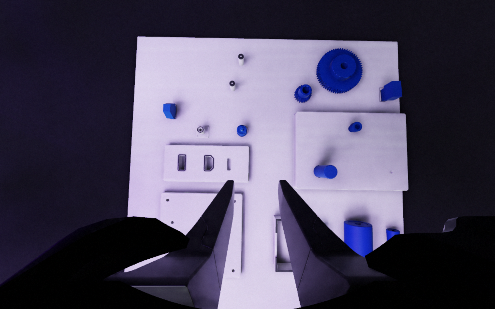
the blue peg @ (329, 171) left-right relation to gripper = Right.
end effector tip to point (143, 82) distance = 25.8 centimeters.
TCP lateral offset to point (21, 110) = Left 33.5 centimeters.
